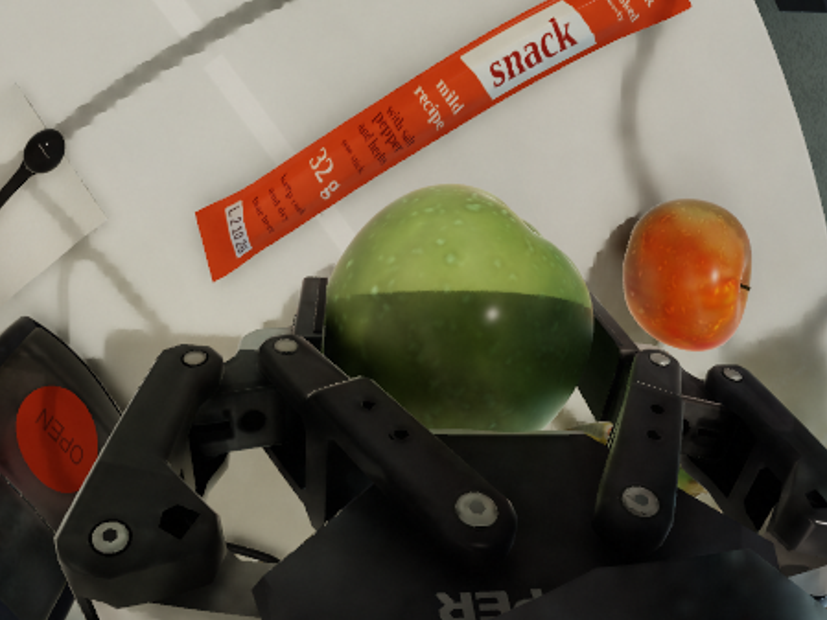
Q1. side-to-side offset of the red long packet seen at [625, 0] from fingertips
(Unit: millimetres) Tell me briefly.
A1. Something like 90 millimetres to the right.

Q2. To get my fingers lined up with the red apple seen at [667, 289], which way and how far do I move sideways, in millimetres? Tell me briefly.
A2. Around 102 millimetres to the right.

Q3. how about the red long packet seen at [625, 0], up or down from the tool axis in the gripper cam? Answer in a sentence.
A3. The gripper should go up.

